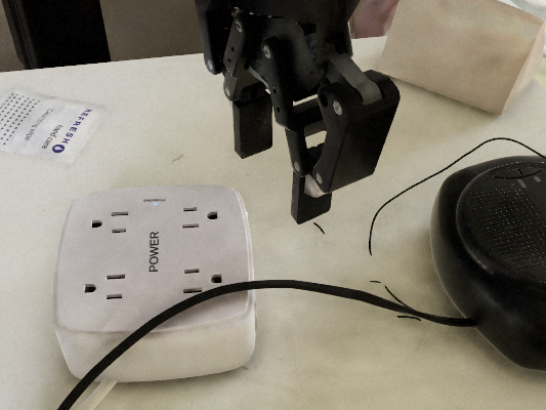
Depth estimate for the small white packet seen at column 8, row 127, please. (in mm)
519 mm
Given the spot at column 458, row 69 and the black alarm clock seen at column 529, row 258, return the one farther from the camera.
The spot at column 458, row 69
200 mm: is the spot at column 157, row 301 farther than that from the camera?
Yes
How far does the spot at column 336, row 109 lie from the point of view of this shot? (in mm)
302 mm
